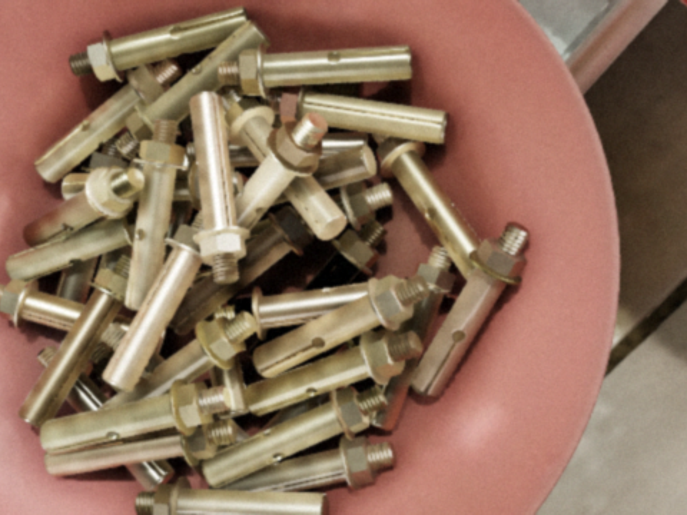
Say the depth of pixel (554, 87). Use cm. 21.8 cm.
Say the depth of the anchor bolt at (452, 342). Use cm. 23.1 cm.
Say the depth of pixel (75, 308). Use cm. 25.8 cm.
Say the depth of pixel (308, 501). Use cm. 23.1 cm.
